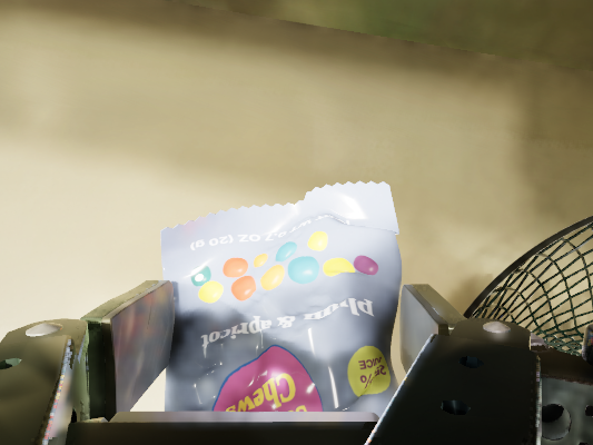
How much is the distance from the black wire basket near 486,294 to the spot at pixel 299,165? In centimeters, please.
I'd say 17.2 cm.
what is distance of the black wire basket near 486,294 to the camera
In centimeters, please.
Approximately 14.6 cm.
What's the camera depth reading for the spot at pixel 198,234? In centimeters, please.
12.2 cm or so.
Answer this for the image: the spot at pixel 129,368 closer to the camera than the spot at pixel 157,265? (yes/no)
yes
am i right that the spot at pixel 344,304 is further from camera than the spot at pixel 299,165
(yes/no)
no
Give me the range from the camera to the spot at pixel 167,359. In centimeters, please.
That's 11.5 cm.
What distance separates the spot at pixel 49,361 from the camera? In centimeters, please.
Somewhere near 4.9 cm.
